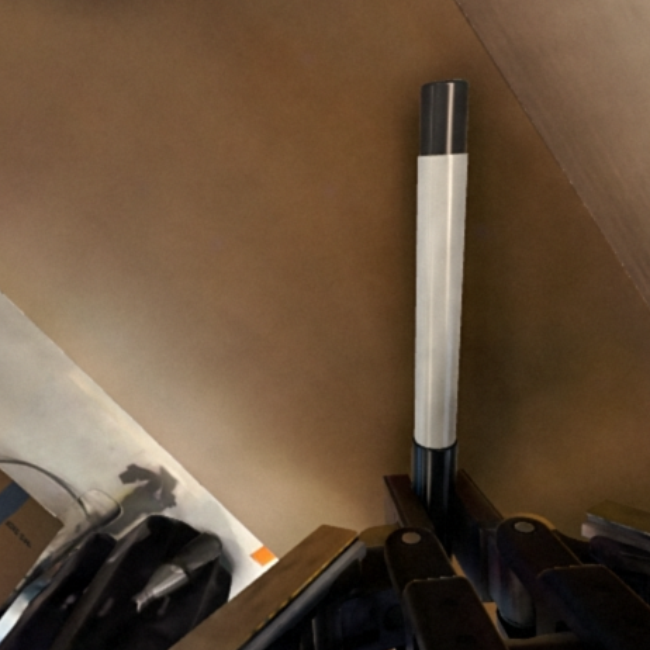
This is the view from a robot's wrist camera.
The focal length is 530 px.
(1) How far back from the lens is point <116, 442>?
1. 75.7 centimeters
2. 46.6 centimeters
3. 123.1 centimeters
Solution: 3. 123.1 centimeters
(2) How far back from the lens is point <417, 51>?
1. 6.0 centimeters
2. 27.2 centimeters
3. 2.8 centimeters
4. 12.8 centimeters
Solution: 4. 12.8 centimeters
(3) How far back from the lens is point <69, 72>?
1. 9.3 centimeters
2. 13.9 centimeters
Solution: 2. 13.9 centimeters
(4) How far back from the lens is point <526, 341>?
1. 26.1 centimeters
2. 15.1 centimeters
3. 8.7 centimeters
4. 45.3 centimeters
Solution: 2. 15.1 centimeters
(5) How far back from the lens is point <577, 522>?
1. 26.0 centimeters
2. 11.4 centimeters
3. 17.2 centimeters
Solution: 3. 17.2 centimeters
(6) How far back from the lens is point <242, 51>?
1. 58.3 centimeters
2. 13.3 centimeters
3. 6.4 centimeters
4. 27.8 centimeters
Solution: 2. 13.3 centimeters
